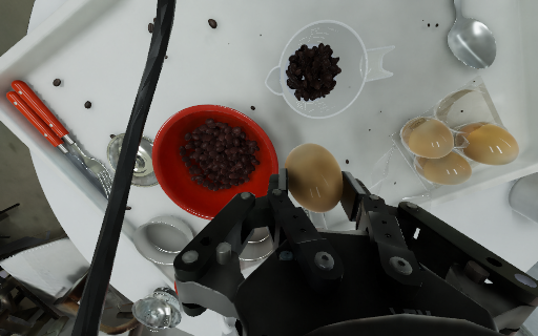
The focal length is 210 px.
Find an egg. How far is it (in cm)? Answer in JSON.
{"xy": [313, 160], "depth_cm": 15.3}
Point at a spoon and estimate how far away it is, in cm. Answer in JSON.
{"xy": [461, 37], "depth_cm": 24.7}
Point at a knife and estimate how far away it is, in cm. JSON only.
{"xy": [27, 109], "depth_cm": 29.3}
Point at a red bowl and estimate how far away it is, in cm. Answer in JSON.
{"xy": [177, 187], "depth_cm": 29.8}
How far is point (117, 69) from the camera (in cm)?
27.8
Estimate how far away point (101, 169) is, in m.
0.34
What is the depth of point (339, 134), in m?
0.30
